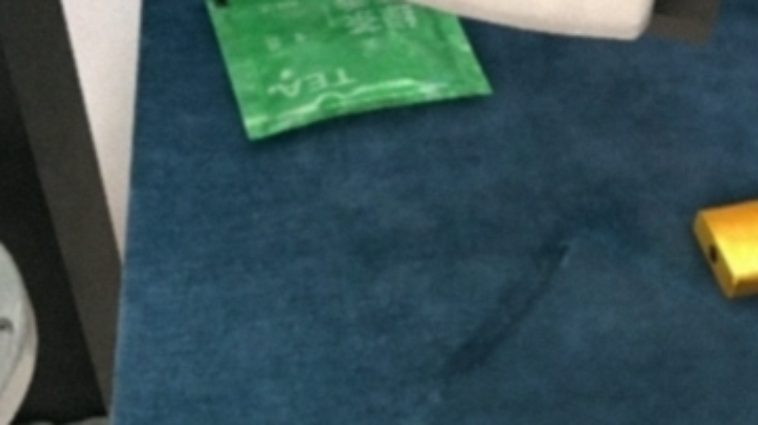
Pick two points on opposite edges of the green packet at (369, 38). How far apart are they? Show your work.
Actual size ≈ 9.7 cm
Edges: (228, 66), (458, 22)
Size in pixels = √((458 − 228)² + (66 − 22)²) = 234 px
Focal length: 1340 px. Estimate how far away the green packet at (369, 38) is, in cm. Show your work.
Depth = focal length × actual size / size in pixels = 1340 × 9.7 / 234 = 55.5 cm
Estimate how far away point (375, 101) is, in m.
0.526
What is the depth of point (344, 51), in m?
0.539
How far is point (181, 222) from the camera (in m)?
0.491
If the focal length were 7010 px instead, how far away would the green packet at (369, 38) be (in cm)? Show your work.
Depth = focal length × actual size / size in pixels = 7010 × 9.7 / 234 = 290.6 cm
